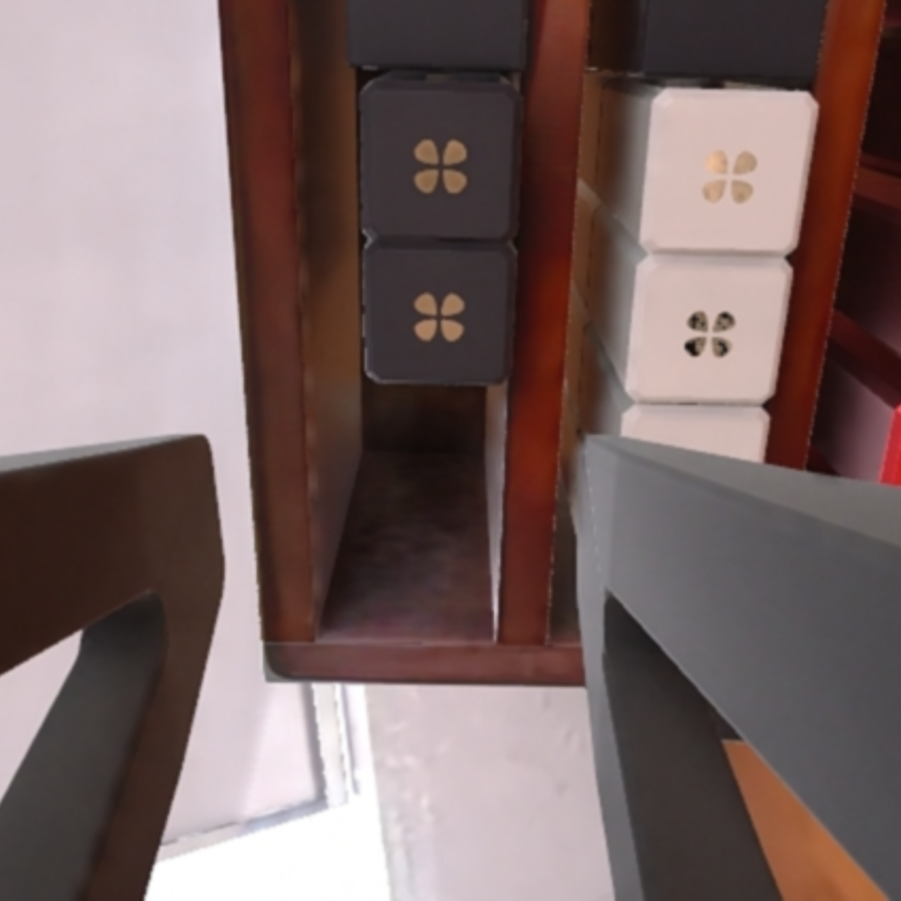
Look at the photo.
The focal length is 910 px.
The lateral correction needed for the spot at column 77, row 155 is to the left.
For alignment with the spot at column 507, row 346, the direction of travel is right.
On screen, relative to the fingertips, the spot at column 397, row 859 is lower.
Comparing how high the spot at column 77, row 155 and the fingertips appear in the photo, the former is higher.
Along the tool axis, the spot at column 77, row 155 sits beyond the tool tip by 0.242 metres.
